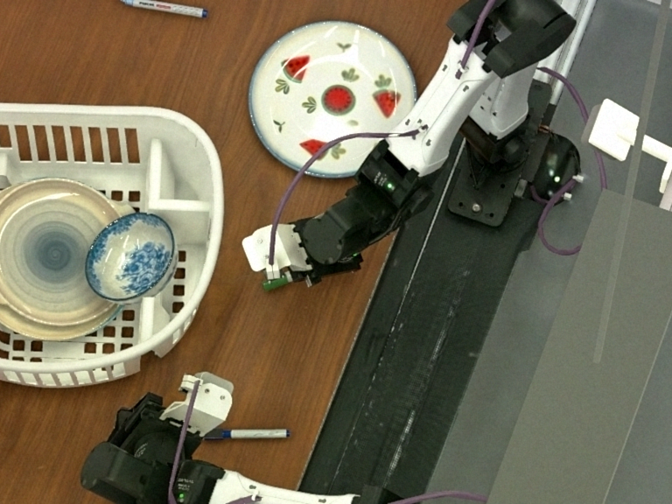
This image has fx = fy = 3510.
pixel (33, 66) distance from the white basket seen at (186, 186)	0.26 metres
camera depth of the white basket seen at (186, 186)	4.32 metres
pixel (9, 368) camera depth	4.09 metres
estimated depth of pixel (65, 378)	4.24 metres
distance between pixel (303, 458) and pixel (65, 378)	0.30 metres
